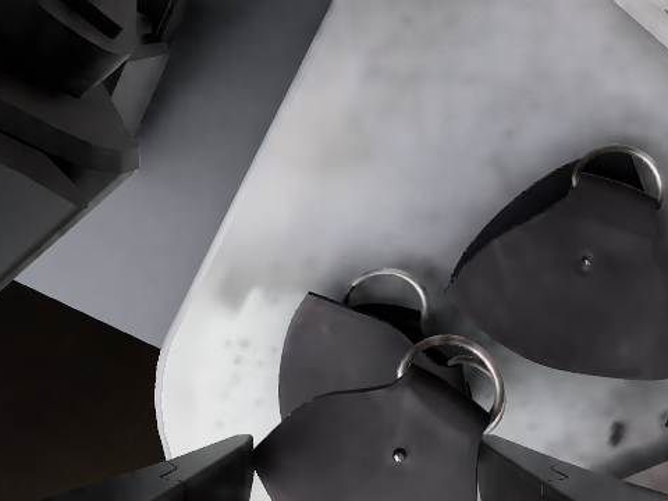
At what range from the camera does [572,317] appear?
0.747 feet

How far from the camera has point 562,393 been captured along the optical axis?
0.244 meters

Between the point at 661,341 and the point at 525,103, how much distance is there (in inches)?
2.89

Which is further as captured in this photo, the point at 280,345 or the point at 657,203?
the point at 280,345

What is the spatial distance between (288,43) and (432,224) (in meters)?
0.062

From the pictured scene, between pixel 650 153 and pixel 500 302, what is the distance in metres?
0.057

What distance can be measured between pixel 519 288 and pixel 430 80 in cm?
6.1

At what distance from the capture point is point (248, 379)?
0.247 metres

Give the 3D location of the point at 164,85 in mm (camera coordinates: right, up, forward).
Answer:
(-45, 44, 226)

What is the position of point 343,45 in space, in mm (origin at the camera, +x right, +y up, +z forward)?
(2, 53, 219)

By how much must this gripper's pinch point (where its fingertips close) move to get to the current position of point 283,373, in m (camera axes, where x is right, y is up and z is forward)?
(-0.024, 0.014, 0.033)

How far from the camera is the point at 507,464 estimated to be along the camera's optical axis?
0.559 ft

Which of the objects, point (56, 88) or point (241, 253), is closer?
point (56, 88)

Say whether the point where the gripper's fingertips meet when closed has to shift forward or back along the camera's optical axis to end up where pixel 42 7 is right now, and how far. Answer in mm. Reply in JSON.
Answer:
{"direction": "back", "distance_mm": 114}

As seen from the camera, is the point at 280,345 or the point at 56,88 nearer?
the point at 56,88

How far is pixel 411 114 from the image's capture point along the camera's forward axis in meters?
0.223

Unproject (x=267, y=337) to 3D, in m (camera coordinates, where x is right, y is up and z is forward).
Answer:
(-0.019, -0.025, 0.243)

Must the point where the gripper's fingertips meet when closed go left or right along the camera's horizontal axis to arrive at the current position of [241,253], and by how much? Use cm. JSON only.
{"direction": "left", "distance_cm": 3.5}

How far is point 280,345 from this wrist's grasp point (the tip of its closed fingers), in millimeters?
50

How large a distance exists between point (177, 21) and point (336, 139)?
5.0 cm

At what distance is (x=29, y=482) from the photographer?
27.1 centimetres

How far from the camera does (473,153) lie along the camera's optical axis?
0.225 m

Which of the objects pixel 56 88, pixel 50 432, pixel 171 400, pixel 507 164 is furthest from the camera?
pixel 50 432

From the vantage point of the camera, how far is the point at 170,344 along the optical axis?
0.803 feet

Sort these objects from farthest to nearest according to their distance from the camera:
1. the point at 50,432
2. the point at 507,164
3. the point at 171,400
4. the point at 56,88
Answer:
the point at 50,432
the point at 171,400
the point at 507,164
the point at 56,88

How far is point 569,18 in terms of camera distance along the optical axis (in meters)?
0.215

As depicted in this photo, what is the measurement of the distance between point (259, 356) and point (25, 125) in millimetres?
163
